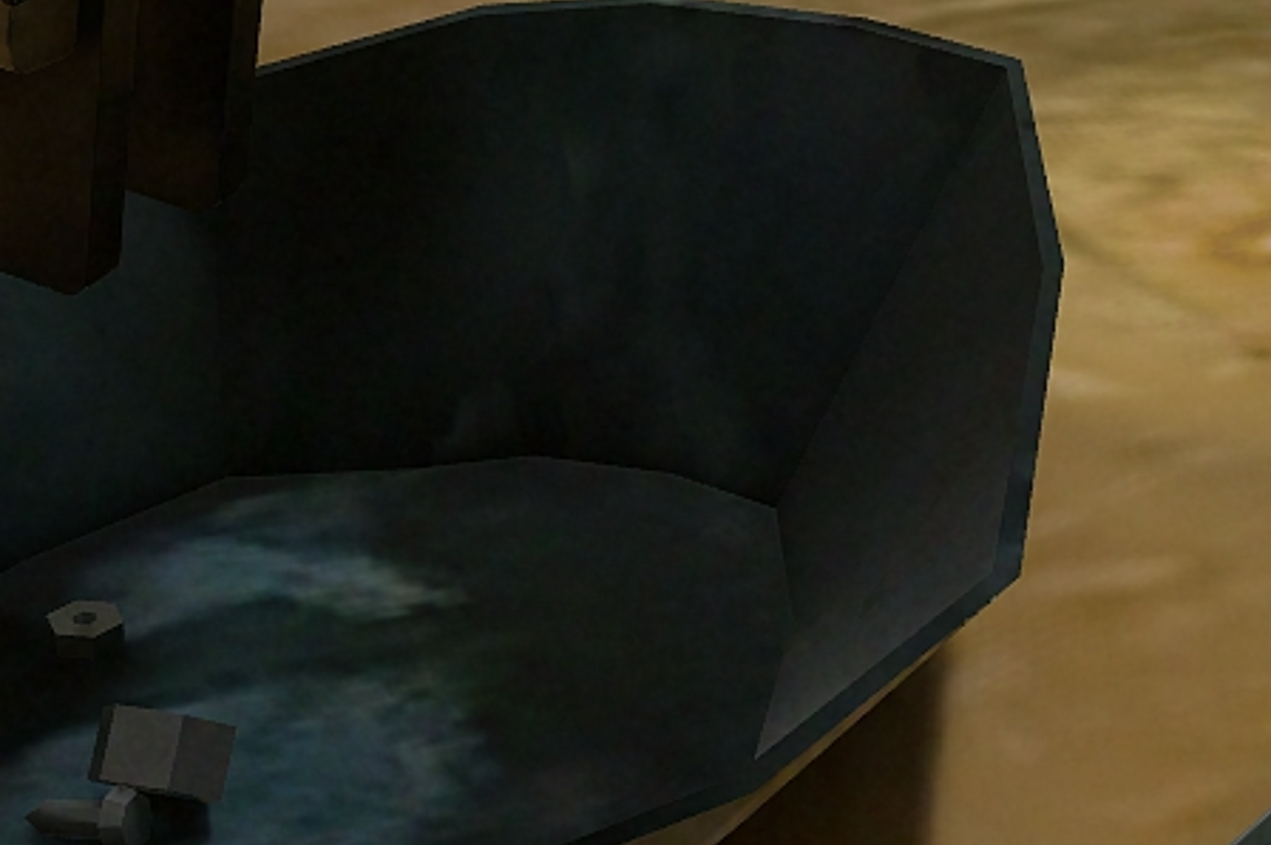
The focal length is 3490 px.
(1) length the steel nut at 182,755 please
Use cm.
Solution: ~1.4 cm
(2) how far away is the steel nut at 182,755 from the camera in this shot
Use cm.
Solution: ~36.9 cm
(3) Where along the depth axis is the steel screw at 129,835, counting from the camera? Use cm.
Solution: ~36.6 cm
